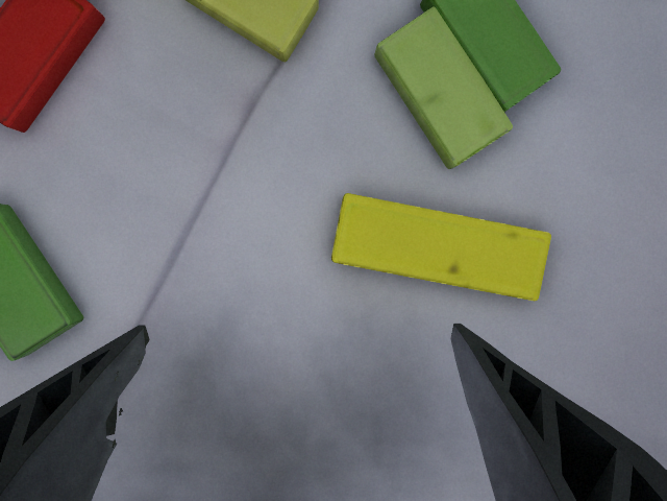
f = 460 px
Before I do anything, I need to know how wide the long yellow block near (x=515, y=260) is.

30 millimetres

Length of the light green block near (x=451, y=123)?

61 millimetres

